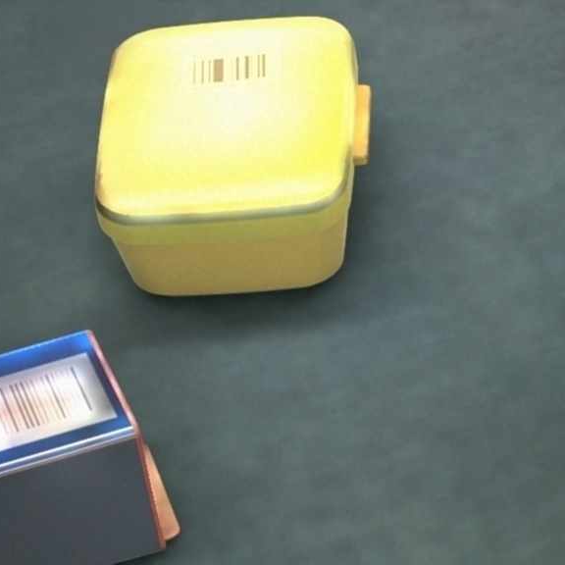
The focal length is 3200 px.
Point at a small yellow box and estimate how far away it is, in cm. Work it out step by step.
Pixel: (228, 139)
Endpoints: (97, 163), (368, 150)
Size in pixels = √((368 − 97)² + (163 − 150)²) = 271 px
Actual size ≈ 8.2 cm
Distance from the camera = focal length × actual size ÷ size in pixels = 3200 × 8.2 ÷ 271 = 96.8 cm
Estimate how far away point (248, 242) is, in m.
0.96
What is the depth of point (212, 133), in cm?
97.0
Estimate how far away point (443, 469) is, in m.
0.92
